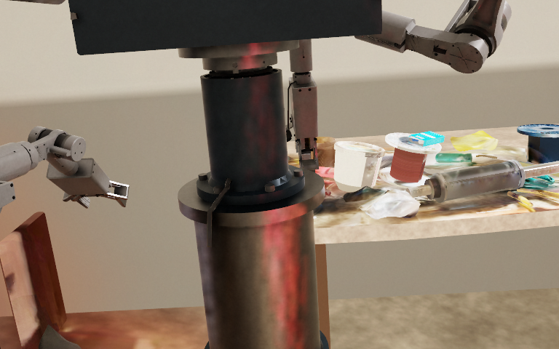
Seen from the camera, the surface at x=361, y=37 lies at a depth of 90.5 cm.
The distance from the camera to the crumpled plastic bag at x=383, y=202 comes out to 104.0 cm.
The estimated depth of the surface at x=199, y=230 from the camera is 57.7 cm.
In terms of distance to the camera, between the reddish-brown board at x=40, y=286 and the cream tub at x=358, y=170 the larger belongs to the reddish-brown board.
